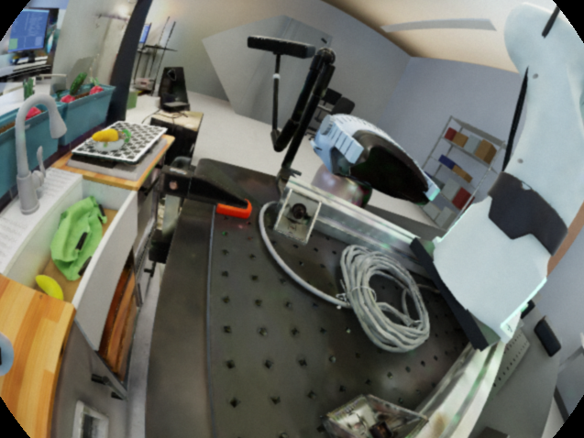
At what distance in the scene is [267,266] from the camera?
0.688 feet

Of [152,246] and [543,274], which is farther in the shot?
[152,246]

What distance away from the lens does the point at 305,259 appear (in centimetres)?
24.0

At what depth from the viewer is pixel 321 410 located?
4.54 inches

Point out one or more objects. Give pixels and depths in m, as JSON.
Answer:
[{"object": "gray faucet", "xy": [58, 129], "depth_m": 0.264}, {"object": "green cloth", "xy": [82, 224], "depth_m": 0.383}, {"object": "round container", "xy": [106, 146], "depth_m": 0.432}]

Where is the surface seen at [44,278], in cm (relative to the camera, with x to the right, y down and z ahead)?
(-44.0, 10.5, 24.0)

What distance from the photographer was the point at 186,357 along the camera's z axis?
0.124 m

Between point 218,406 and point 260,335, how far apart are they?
60mm

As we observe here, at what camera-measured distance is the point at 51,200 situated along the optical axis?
0.989 feet

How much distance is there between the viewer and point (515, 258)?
15.7 centimetres

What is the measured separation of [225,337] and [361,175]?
1.005 ft

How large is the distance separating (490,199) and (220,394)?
308mm

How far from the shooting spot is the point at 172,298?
0.155 m

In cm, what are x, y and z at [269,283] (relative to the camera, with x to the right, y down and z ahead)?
(-1.9, 5.5, 19.4)

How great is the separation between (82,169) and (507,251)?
2.611 ft

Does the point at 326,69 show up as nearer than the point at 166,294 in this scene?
No

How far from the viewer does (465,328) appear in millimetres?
179

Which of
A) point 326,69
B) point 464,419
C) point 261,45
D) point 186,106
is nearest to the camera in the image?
point 464,419
